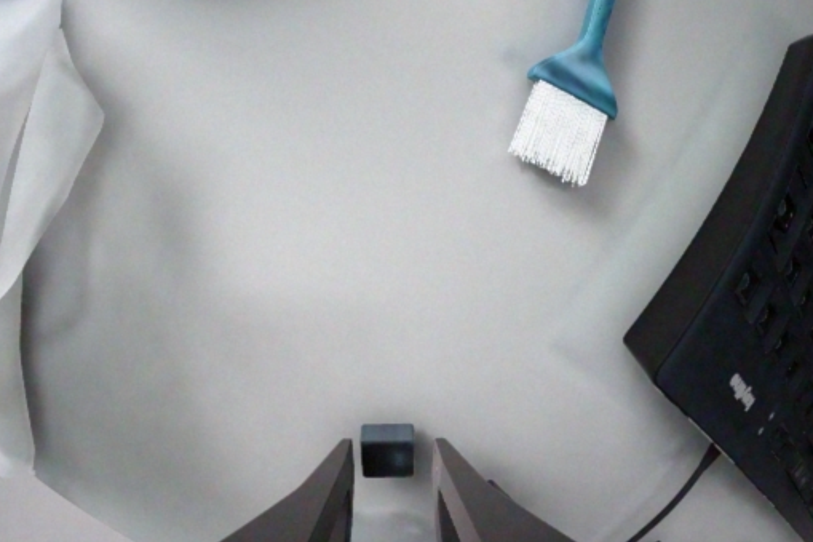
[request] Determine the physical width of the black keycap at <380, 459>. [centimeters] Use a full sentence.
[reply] To grasp the black keycap at <380, 459>, the gripper must open about 1.6 cm.
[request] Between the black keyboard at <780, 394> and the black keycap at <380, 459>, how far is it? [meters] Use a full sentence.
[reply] The black keycap at <380, 459> and the black keyboard at <780, 394> are 0.148 m apart.
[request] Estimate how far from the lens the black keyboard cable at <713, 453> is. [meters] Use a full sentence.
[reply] The black keyboard cable at <713, 453> is at a depth of 0.109 m.
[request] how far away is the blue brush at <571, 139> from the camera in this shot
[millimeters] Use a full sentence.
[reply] From the viewpoint of this photo, the blue brush at <571, 139> is 81 mm away.
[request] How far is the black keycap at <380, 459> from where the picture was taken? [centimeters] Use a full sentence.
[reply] The black keycap at <380, 459> is at a depth of 11.3 cm.
